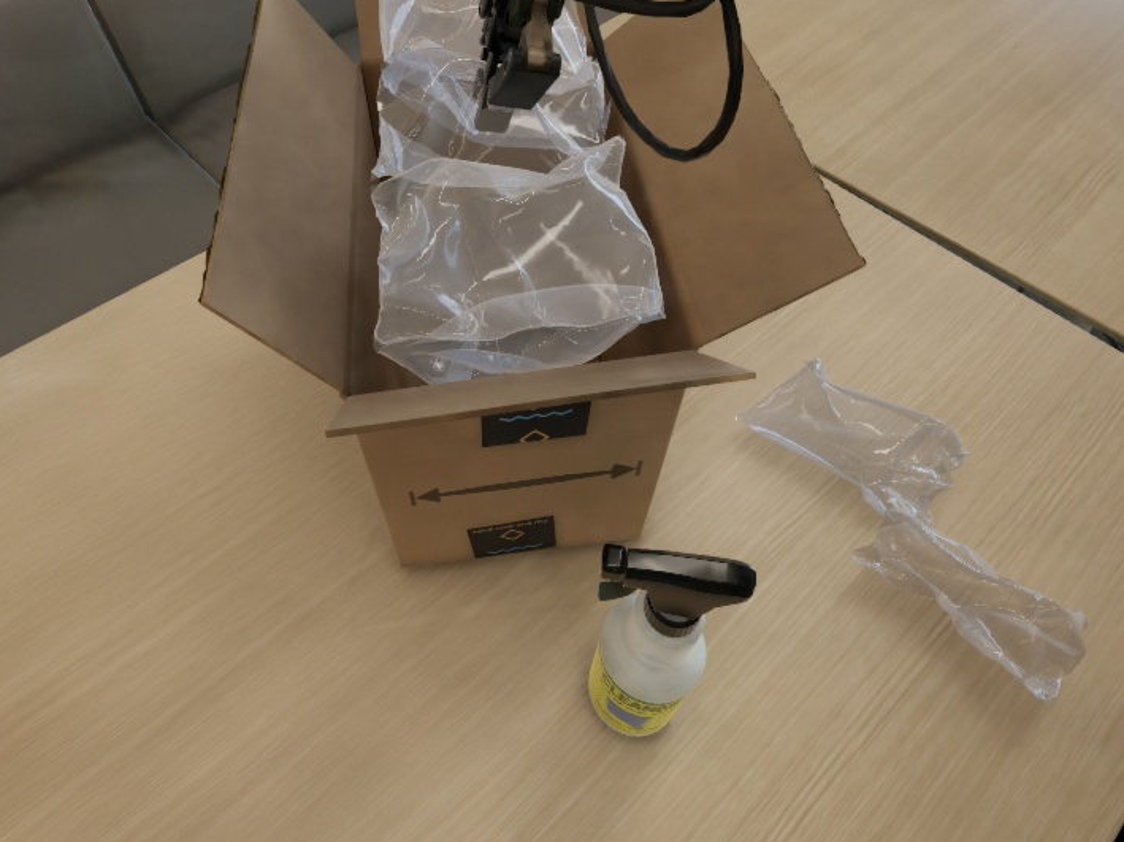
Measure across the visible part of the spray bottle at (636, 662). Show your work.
Physical span ~ 6.3 cm
Edge pixels: (597, 647), (694, 686)
Apparent span = sqrt((694 - 597)**2 + (686 - 647)**2) = 105 px
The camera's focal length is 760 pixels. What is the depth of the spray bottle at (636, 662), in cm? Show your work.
Distance = focal length * physical span / apparent span = 760 * 6.3 / 105 = 45.6 cm
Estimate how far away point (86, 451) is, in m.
0.71
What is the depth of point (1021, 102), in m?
1.01
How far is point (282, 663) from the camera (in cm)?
59.3
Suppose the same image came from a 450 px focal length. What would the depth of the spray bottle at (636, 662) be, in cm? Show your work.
Distance = focal length * physical span / apparent span = 450 * 6.3 / 105 = 27.0 cm
